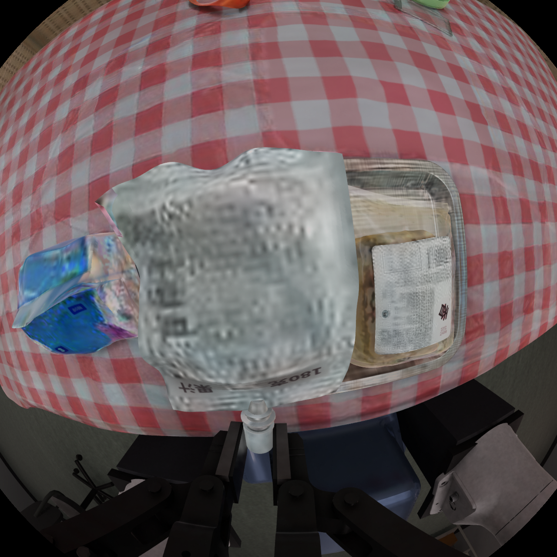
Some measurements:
Compute the norm of the vector from the surface at (257, 289) to the surface at (214, 290). (in cm) -> I get 1.6 cm.
Not the pixel distance, the real one: how far is the surface at (231, 456) from the surface at (305, 310), in cm? -> 6.7 cm or so.
What's the range from the camera to the surface at (442, 293), in cm? -> Roughly 13.4 cm.
